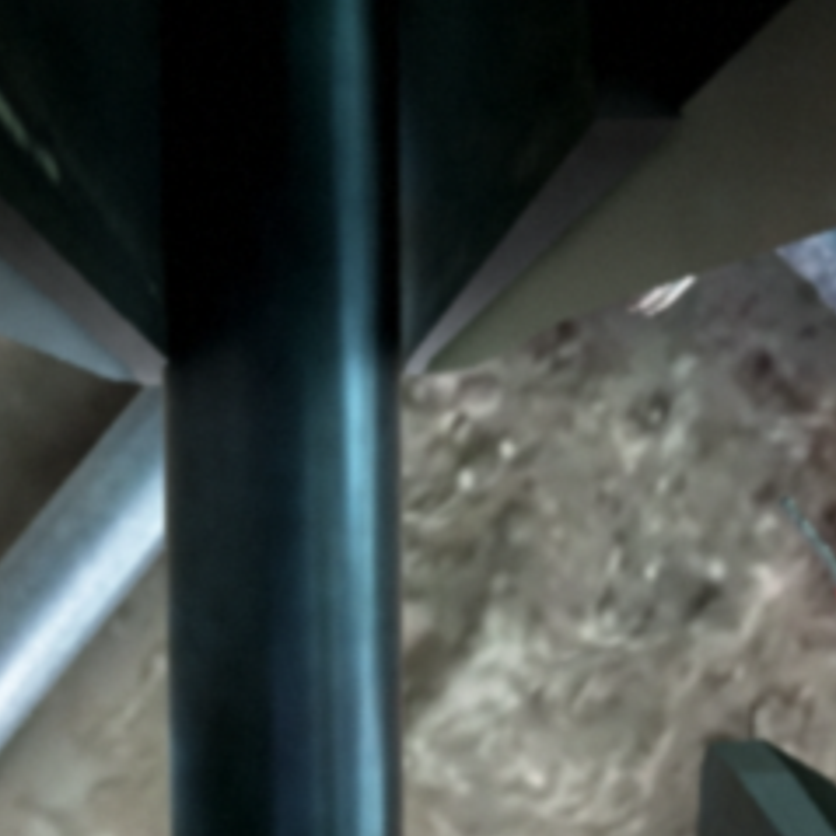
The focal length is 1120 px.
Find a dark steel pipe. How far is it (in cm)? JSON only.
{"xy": [281, 309], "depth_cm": 7.9}
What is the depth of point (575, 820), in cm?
23.1
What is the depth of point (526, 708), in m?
0.226
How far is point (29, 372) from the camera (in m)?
0.216
